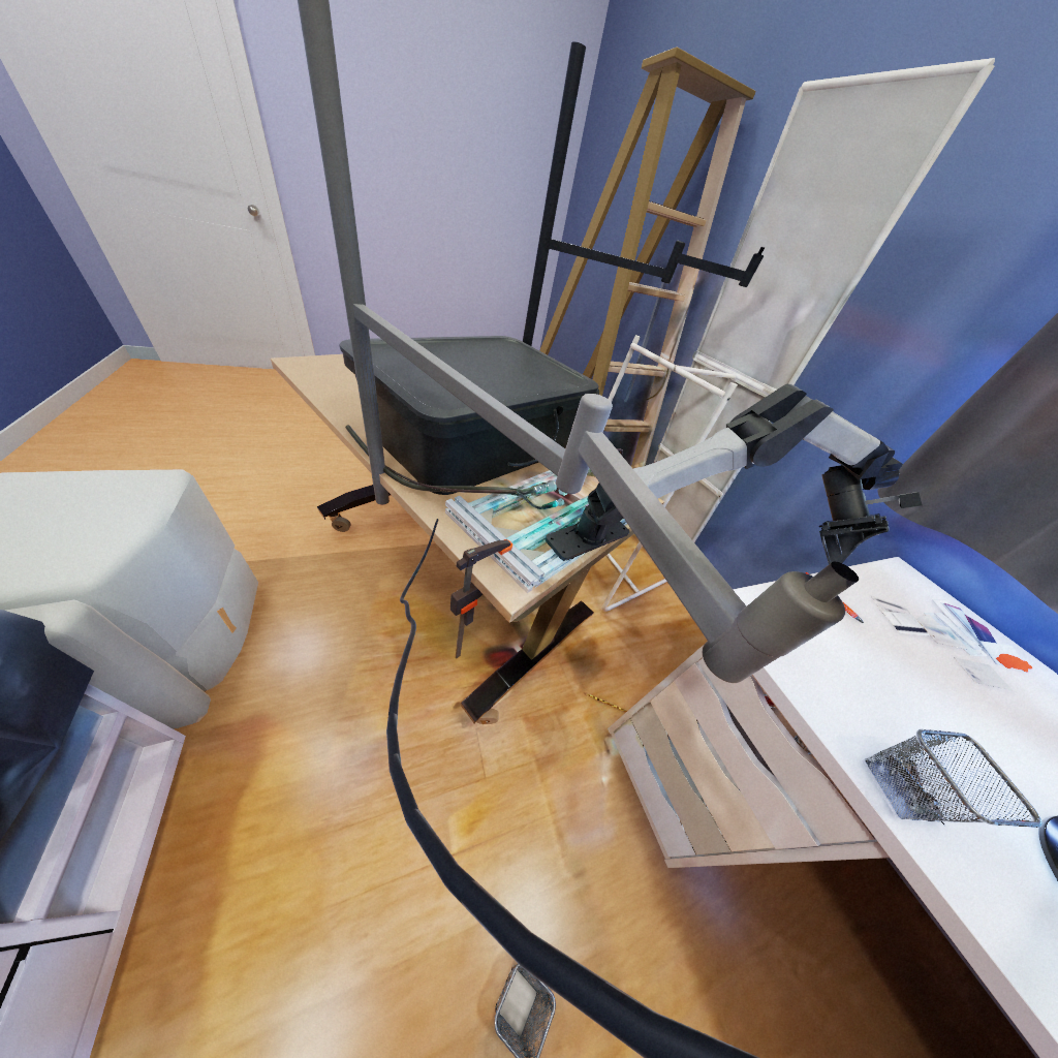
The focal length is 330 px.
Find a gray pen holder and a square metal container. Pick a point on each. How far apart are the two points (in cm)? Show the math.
Gray pen holder: at (887, 787), depth ≈ 48.2 cm
Square metal container: at (517, 1005), depth ≈ 72.9 cm
Difference across the image ≈ 86.5 cm
Depth difference = 72.9 - 48.2 = 24.7 cm
Distance = sqrt(difference across the image^2 + depth difference^2) = sqrt(86.5^2 + 24.7^2) = 90.0 cm
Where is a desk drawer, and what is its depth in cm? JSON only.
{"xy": [696, 682], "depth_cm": 76.5}
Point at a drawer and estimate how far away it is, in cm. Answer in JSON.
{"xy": [709, 779], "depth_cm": 76.7}
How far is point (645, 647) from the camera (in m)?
1.440
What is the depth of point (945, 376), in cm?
86.4
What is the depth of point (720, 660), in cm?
17.1
